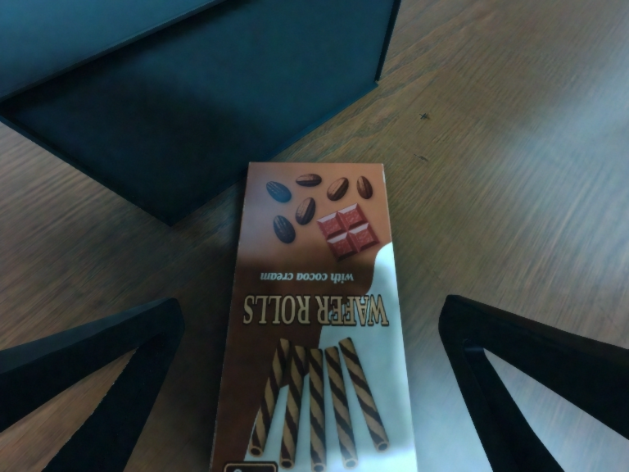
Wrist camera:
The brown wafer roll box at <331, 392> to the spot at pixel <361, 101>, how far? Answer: 18.6 cm
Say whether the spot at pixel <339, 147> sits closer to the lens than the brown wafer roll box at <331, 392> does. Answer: no
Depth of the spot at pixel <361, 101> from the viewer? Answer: 17.1 cm
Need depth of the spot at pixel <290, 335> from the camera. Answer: 9.4 cm
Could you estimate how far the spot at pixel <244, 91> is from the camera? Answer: 10.8 cm
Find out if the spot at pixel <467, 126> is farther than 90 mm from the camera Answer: yes
